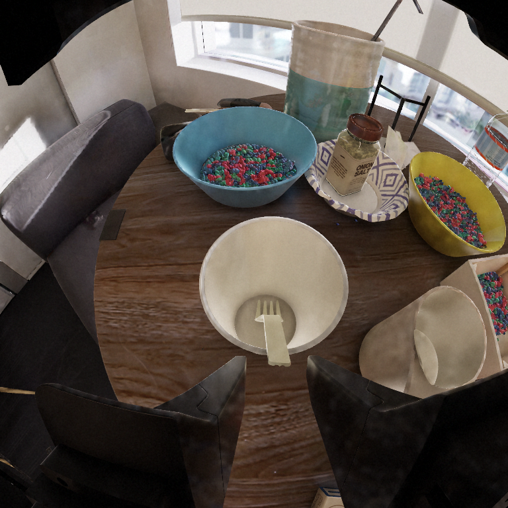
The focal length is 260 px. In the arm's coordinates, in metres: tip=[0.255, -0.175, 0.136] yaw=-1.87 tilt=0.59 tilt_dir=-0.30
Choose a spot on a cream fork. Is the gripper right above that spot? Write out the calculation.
Cream fork: at (278, 344)
Spot straight below the gripper: (262, 378)
Gap right in the image ~ 0.002 m
Gap up in the image ~ 0.013 m
Image right, in the arm's axes = (cos(yaw), sin(yaw)) = (cos(-1.87), sin(-1.87)) = (-0.295, -0.956)
Image up, in the arm's axes = (-sin(yaw), cos(yaw)) = (0.956, -0.295)
Move = gap right * image right + gap up * image up = 0.002 * (-0.295, -0.956) + 0.013 * (0.956, -0.295) = (0.012, -0.006) m
Goal = tip + move = (0.255, -0.175) + (0.012, -0.006) = (0.267, -0.181) m
Length of the move = sqrt(0.012**2 + (-0.006)**2) = 0.013 m
Lined up (within 0.02 m)? 0.013 < 0.02, so yes
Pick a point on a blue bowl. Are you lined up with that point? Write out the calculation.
Blue bowl: at (232, 161)
Spot straight below the gripper: (262, 378)
Gap right in the image ~ -0.043 m
Gap up in the image ~ 0.262 m
Image right, in the arm's axes = (cos(yaw), sin(yaw)) = (cos(-1.87), sin(-1.87)) = (-0.295, -0.956)
Image up, in the arm's axes = (-sin(yaw), cos(yaw)) = (0.956, -0.295)
Move = gap right * image right + gap up * image up = -0.043 * (-0.295, -0.956) + 0.262 * (0.956, -0.295) = (0.263, -0.036) m
Goal = tip + move = (0.255, -0.175) + (0.263, -0.036) = (0.518, -0.211) m
Length of the move = sqrt(0.263**2 + (-0.036)**2) = 0.265 m
Lined up (within 0.02 m)? 0.265 >= 0.02, so no
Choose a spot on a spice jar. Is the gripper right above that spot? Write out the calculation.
Spice jar: at (346, 163)
Spot straight below the gripper: (262, 378)
Gap right in the image ~ 0.099 m
Gap up in the image ~ 0.231 m
Image right, in the arm's axes = (cos(yaw), sin(yaw)) = (cos(-1.87), sin(-1.87)) = (-0.295, -0.956)
Image up, in the arm's axes = (-sin(yaw), cos(yaw)) = (0.956, -0.295)
Move = gap right * image right + gap up * image up = 0.099 * (-0.295, -0.956) + 0.231 * (0.956, -0.295) = (0.192, -0.163) m
Goal = tip + move = (0.255, -0.175) + (0.192, -0.163) = (0.447, -0.338) m
Length of the move = sqrt(0.192**2 + (-0.163)**2) = 0.252 m
Lined up (within 0.02 m)? 0.252 >= 0.02, so no
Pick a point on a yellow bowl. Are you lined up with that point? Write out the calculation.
Yellow bowl: at (454, 192)
Spot straight below the gripper: (262, 378)
Gap right in the image ~ 0.307 m
Gap up in the image ~ 0.238 m
Image right, in the arm's axes = (cos(yaw), sin(yaw)) = (cos(-1.87), sin(-1.87)) = (-0.295, -0.956)
Image up, in the arm's axes = (-sin(yaw), cos(yaw)) = (0.956, -0.295)
Move = gap right * image right + gap up * image up = 0.307 * (-0.295, -0.956) + 0.238 * (0.956, -0.295) = (0.137, -0.364) m
Goal = tip + move = (0.255, -0.175) + (0.137, -0.364) = (0.392, -0.539) m
Length of the move = sqrt(0.137**2 + (-0.364)**2) = 0.389 m
Lined up (within 0.02 m)? 0.389 >= 0.02, so no
